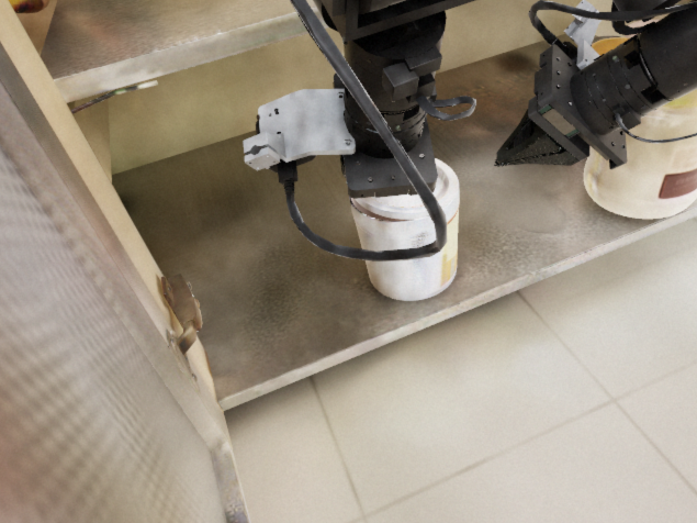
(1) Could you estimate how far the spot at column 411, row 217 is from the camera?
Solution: 490 mm
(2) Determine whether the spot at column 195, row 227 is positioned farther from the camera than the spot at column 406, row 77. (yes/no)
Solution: yes
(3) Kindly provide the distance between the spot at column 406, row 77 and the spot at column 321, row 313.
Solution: 344 mm
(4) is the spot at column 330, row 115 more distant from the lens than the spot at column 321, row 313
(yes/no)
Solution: no
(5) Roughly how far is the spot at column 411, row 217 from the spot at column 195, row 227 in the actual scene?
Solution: 365 mm
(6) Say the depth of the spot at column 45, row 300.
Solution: 247 mm
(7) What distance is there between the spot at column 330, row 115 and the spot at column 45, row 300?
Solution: 221 mm
